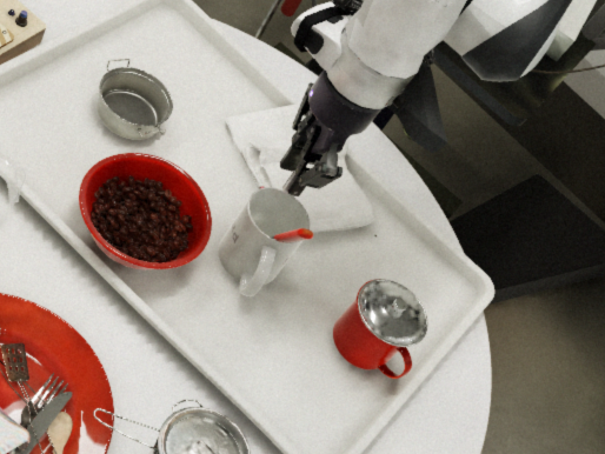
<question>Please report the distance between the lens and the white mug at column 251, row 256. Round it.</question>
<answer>The depth is 4 ft.</answer>
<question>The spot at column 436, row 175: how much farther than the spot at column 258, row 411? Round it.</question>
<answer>5 ft farther.</answer>
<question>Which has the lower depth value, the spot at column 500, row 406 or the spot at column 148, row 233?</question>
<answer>the spot at column 148, row 233</answer>
